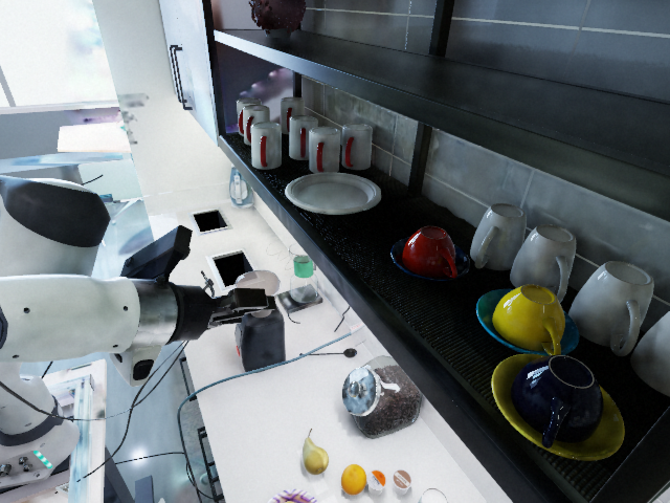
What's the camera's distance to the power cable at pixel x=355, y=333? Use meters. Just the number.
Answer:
1.2
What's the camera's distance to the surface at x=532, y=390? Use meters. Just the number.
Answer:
0.4
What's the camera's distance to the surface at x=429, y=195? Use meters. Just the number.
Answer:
0.9
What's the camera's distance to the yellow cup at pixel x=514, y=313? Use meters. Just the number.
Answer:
0.5
